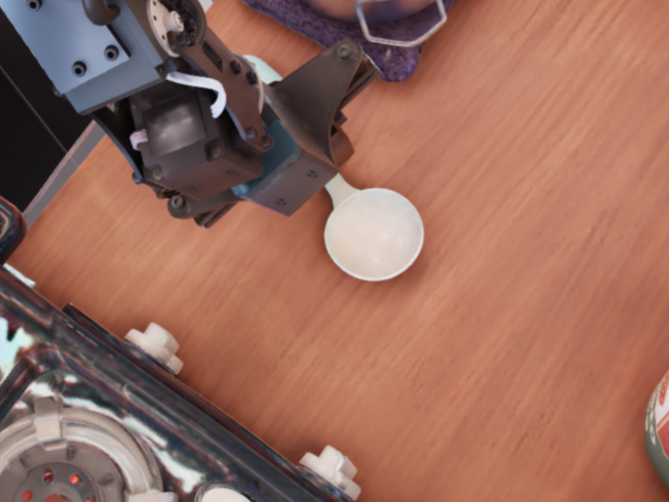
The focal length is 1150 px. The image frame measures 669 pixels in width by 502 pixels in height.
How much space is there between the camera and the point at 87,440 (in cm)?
44.3

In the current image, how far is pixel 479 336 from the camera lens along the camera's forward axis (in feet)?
1.603

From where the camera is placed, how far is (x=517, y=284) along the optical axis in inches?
19.47

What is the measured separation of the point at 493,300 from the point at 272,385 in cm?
10.1

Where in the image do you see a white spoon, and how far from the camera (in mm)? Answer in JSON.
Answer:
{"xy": [361, 237], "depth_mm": 506}

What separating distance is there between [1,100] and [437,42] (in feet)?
1.511

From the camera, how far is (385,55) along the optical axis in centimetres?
51.9

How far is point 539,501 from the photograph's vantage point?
0.463 m

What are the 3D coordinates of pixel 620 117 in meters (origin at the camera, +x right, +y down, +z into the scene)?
(0.128, -0.060, 0.515)

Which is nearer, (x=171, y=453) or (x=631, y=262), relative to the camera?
(x=171, y=453)

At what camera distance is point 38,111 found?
3.829 feet

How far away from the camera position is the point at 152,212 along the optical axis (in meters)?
0.523

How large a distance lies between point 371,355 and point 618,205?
127mm

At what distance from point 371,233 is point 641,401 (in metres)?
0.134

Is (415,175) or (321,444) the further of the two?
(415,175)

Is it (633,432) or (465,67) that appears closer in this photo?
(633,432)

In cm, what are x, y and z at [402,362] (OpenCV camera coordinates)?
(2.9, 4.8, 48.8)

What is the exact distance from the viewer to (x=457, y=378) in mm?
483
